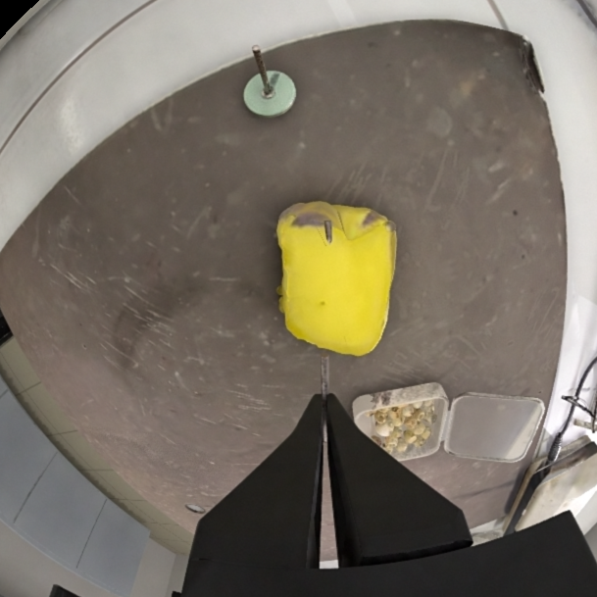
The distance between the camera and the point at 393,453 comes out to 0.182 m.
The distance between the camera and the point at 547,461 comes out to 0.191 m.
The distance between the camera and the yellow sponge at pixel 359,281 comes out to 0.118 m.
